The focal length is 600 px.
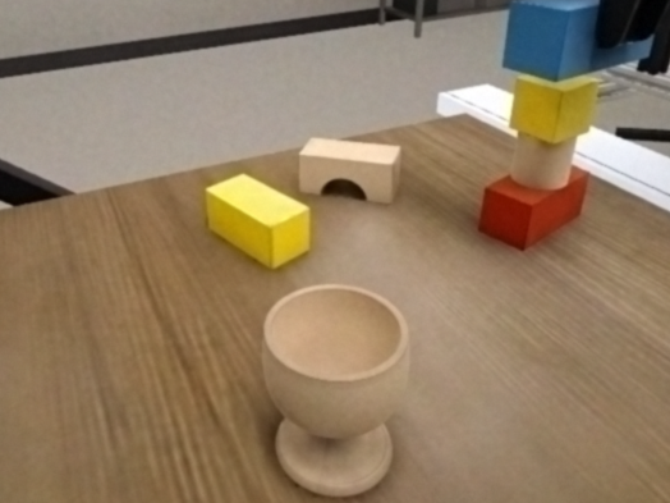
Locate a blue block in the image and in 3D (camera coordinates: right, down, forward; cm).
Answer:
(554, 47), at (9.0, -8.6, 25.7)

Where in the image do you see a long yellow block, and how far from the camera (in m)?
(269, 213), 0.324 m

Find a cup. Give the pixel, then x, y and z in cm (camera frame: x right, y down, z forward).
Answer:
(335, 399), at (-0.1, 4.4, 18.7)

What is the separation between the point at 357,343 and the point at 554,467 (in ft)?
0.267

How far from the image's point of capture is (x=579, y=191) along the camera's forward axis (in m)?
0.369

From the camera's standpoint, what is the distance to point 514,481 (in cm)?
22.8

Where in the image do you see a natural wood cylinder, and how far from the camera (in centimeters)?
(542,170), 34.1 centimeters

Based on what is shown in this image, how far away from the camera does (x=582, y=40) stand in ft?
0.849

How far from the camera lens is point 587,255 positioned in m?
0.348

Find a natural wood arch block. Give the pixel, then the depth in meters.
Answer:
[350,163], 0.381 meters

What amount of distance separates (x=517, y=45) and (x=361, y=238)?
13.6 centimetres

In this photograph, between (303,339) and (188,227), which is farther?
(188,227)

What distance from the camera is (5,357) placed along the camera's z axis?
0.869 ft

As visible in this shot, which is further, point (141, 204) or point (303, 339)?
point (141, 204)

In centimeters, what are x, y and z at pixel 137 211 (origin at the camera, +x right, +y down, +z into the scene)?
(-13.0, -2.6, 37.8)

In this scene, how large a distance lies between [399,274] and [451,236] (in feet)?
0.169

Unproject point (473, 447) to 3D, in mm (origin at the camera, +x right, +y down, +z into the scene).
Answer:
(49, 71, 239)

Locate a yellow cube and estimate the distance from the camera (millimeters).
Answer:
(529,114), 330 millimeters

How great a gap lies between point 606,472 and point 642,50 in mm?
182

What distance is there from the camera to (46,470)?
21.9 centimetres

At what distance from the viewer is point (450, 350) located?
0.924 ft

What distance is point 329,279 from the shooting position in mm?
323
